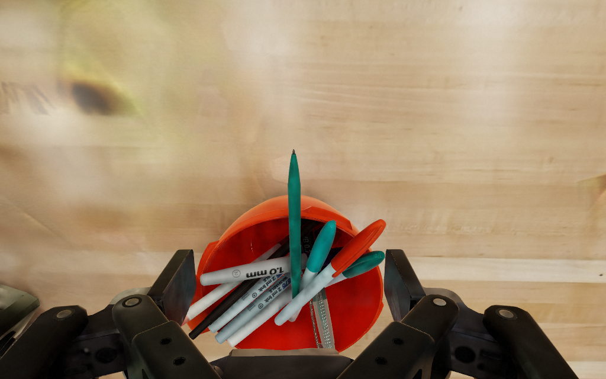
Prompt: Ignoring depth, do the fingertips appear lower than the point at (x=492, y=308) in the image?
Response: No.

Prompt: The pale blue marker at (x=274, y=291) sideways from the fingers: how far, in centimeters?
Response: Probably 1.8 centimeters left.

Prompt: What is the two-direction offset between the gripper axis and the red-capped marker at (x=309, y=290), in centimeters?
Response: It's 1.1 centimeters right and 7.6 centimeters down in the gripper's frame.

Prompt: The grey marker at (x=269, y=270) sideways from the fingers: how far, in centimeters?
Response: Probably 2.0 centimeters left.

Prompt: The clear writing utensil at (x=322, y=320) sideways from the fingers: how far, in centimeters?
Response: Probably 2.1 centimeters right.

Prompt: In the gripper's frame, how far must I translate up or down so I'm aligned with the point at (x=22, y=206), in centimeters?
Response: In the tool frame, the vertical correction needed to align with the point at (x=22, y=206) is 3.6 centimeters down.

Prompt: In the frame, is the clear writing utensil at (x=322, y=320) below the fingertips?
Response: Yes.

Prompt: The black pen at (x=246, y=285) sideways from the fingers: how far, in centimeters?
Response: Probably 3.9 centimeters left.

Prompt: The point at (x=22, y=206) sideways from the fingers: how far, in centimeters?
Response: Probably 25.1 centimeters left.

